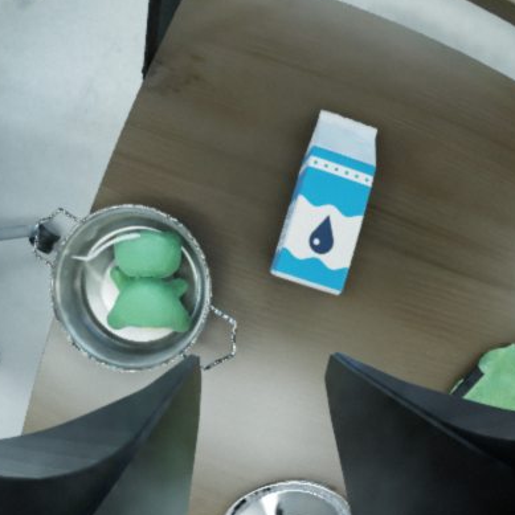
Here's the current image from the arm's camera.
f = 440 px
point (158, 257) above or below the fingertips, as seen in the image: Above
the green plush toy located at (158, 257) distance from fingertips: 144 millimeters
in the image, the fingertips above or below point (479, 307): Below
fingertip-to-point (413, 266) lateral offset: Right by 112 millimeters
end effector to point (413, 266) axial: 137 millimeters
